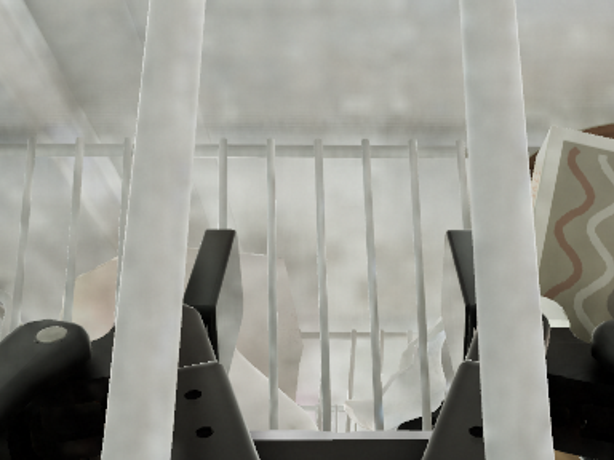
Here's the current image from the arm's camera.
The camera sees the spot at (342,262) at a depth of 0.357 meters.
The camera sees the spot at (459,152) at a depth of 0.243 meters.
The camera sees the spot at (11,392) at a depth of 0.134 meters.
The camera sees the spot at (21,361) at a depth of 0.140 meters.
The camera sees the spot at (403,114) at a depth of 0.243 meters.
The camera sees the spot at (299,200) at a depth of 0.300 meters.
